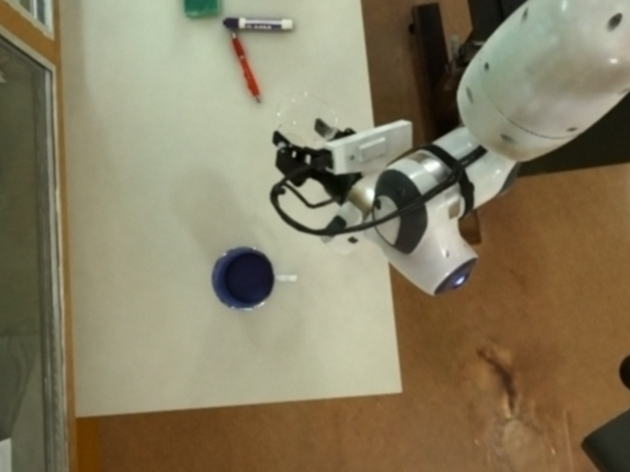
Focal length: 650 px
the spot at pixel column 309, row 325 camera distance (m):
1.087
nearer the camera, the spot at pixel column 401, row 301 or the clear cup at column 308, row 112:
clear cup at column 308, row 112
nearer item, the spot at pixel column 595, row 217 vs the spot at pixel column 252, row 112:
spot at pixel column 252, row 112
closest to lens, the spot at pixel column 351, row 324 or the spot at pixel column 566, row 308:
spot at pixel column 351, row 324
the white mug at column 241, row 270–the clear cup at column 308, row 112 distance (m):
0.288
